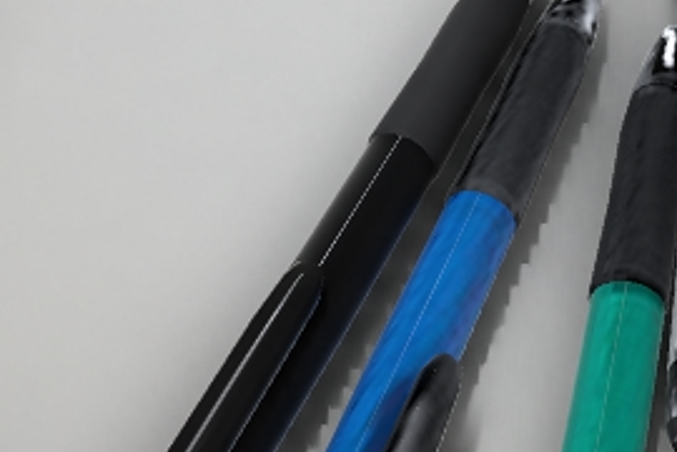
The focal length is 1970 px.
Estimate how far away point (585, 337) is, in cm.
25.8
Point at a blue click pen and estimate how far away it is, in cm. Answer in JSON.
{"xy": [537, 91], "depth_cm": 28.0}
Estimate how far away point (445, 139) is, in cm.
27.2
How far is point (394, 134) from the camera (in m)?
0.27
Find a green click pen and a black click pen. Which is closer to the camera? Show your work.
Green click pen: pixel (643, 192), depth ≈ 27.2 cm
Black click pen: pixel (272, 377), depth ≈ 23.4 cm
Compare the depths: 23.4 < 27.2
Closer: black click pen
